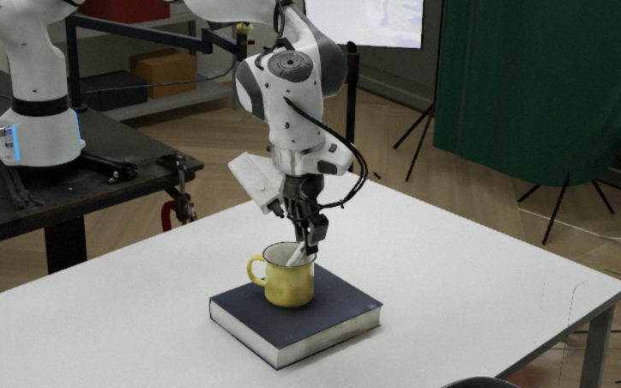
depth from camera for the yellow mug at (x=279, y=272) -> approx. 1.66 m
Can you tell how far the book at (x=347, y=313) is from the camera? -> approx. 1.67 m
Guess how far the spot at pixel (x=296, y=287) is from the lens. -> approx. 1.67 m
